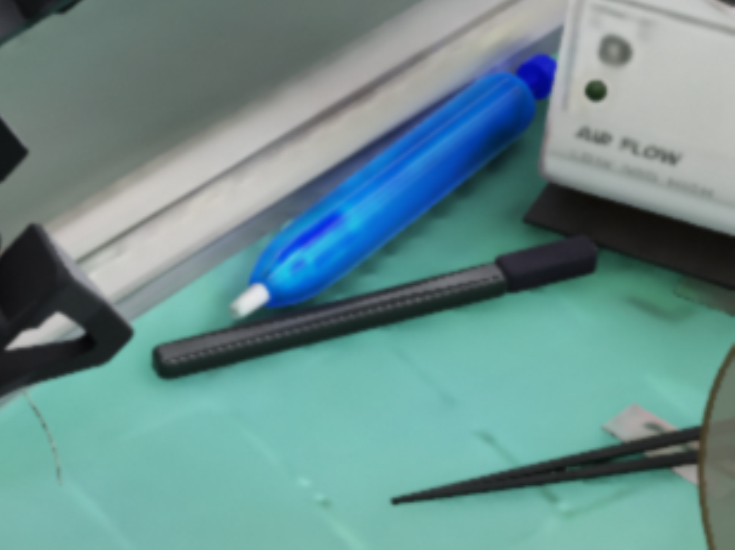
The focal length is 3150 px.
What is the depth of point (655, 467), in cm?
105.3
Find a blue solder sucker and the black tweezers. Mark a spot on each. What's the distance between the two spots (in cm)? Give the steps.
Blue solder sucker: pixel (510, 108), depth ≈ 118.3 cm
Black tweezers: pixel (491, 482), depth ≈ 104.6 cm
Gap across the image ≈ 13.0 cm
Depth gap = 118.3 − 104.6 = 13.7 cm
Total distance = √(gap across the image² + depth gap²) = √(13.0² + 13.7²) = 18.9 cm
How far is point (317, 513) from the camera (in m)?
1.04
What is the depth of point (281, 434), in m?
1.07
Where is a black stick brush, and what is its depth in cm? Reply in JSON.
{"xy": [443, 291], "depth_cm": 111.8}
